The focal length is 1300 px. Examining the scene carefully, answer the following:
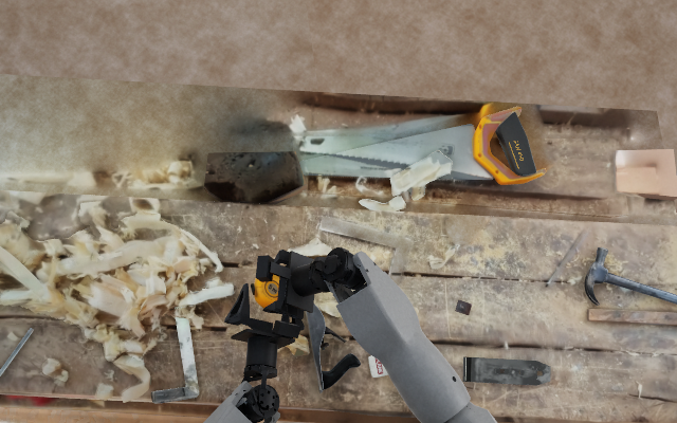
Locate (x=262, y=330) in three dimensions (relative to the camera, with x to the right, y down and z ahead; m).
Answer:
(-0.140, 0.220, 2.395)

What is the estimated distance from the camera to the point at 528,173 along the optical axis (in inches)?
106.00

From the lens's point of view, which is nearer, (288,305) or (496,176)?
(288,305)

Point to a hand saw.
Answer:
[458, 148]

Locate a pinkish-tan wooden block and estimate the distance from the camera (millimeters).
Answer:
(634, 179), 2722 millimeters

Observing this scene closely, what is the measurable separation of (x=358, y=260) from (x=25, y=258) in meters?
0.74

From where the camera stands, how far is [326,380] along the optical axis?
256.3cm

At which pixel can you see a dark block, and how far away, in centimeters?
(280, 183), 266.9 centimeters

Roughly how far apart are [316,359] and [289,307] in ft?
0.65

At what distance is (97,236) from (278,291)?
1.463ft

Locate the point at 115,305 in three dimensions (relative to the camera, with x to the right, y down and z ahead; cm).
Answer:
(-44.2, 18.6, 257.6)

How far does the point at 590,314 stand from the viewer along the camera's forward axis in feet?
8.67

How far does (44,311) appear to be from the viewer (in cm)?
259.0

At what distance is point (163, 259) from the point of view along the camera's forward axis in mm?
2601

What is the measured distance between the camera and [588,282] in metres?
2.64

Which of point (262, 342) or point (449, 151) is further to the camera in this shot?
point (449, 151)

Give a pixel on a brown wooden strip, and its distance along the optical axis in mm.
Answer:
[605, 316], 2644 mm

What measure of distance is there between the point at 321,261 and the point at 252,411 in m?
0.30

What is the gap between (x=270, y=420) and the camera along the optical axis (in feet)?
7.78

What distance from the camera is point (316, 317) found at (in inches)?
101.09
